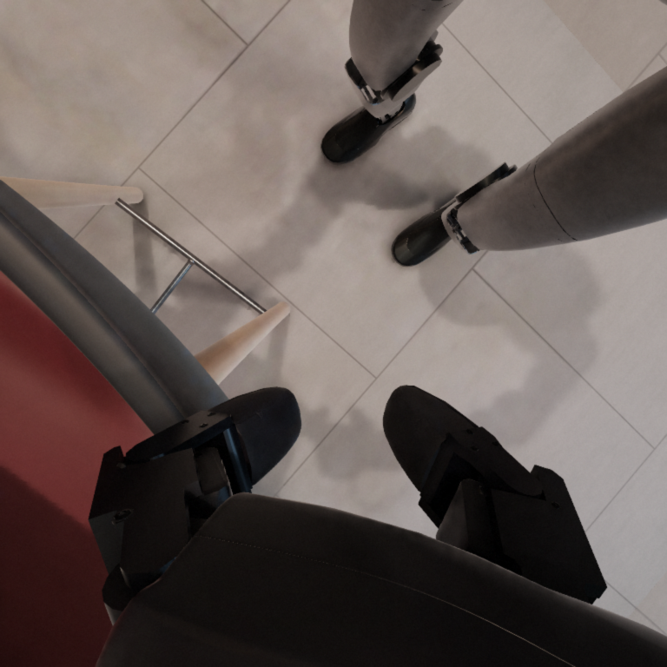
Question: The point at (547,328) is how far from the point at (385,93)? In inches, please. Reply in plain English.
Answer: The actual distance between the point at (385,93) and the point at (547,328) is close to 25.8 inches.

Question: Which one is more distant from the lens: the point at (547,328) or the point at (385,93)? Reply in plain English.
Answer: Comparing the point at (385,93) and the point at (547,328), the more distant object is the point at (547,328).

Question: Estimate depth: the point at (231,421). In inches, please. Reply in plain English.
Answer: As far as I can tell, the point at (231,421) is 5.2 inches from the camera.

